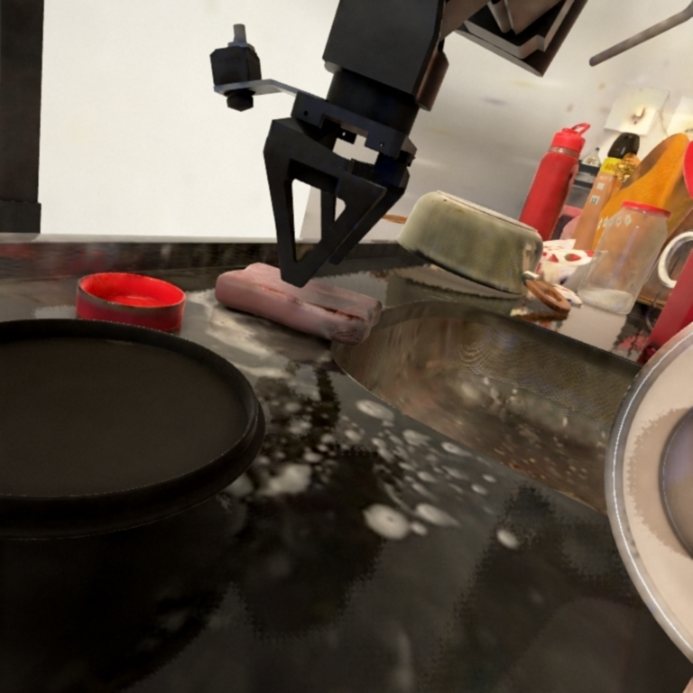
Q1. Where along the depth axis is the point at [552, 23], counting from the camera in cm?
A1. 37.2

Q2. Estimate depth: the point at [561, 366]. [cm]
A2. 52.9

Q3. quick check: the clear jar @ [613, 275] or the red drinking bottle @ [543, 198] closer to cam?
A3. clear jar

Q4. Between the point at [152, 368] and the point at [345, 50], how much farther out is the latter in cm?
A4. 8.8

